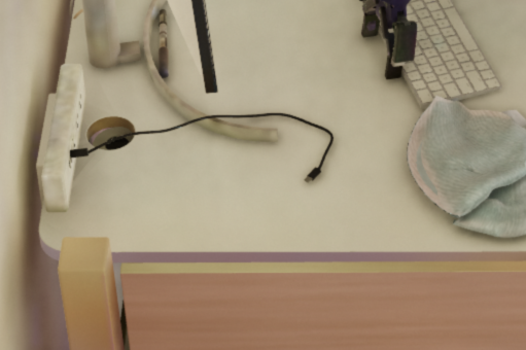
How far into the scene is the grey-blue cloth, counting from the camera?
12.9 feet.

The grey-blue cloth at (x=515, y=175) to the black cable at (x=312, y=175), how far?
0.9 feet.

